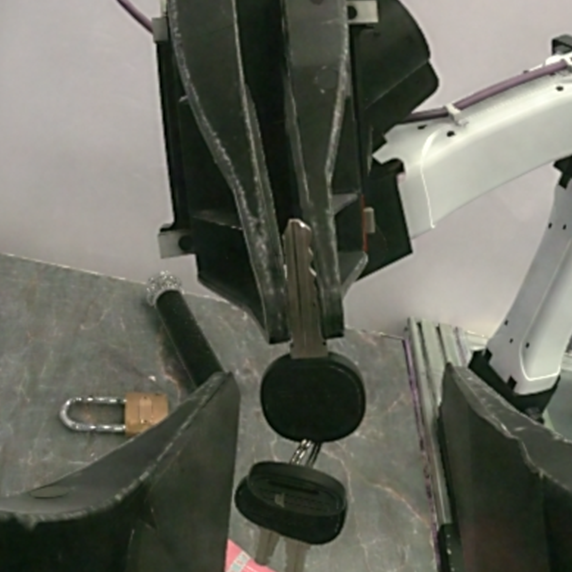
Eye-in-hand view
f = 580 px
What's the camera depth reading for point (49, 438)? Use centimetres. 53.9 cm
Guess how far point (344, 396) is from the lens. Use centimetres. 14.0 cm
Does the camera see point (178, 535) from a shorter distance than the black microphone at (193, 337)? yes
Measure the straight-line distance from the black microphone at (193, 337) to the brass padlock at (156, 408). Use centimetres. 10.4 cm
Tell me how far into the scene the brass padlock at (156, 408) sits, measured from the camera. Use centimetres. 58.5 cm
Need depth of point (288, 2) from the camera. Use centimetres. 17.1 cm
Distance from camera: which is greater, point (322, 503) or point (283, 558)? point (283, 558)
